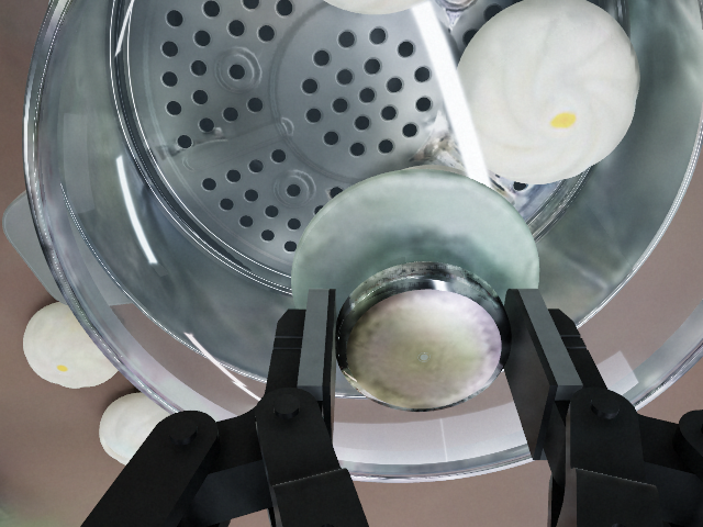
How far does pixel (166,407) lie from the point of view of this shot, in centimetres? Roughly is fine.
24cm
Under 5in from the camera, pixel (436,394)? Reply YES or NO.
NO
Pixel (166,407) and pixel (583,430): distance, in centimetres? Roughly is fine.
17cm
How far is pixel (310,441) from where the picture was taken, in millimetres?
109mm
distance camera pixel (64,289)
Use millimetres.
210mm
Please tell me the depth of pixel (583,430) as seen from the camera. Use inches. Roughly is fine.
4in
